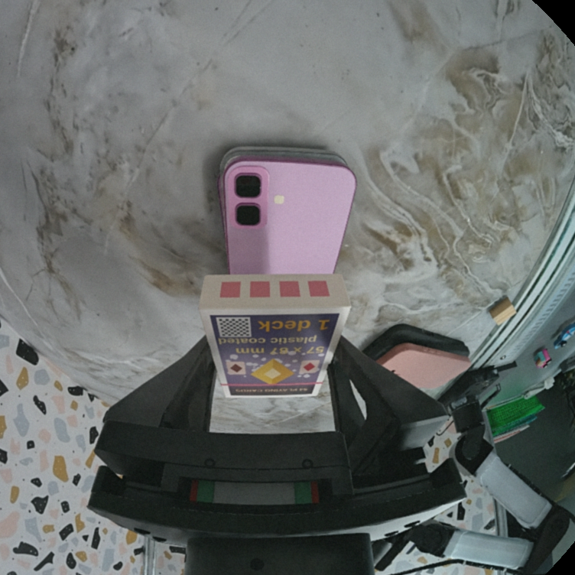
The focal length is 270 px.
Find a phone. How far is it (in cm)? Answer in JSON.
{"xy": [290, 197], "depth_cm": 14.0}
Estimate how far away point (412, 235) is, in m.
0.182
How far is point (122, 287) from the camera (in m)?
0.231
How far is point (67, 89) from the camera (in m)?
0.102
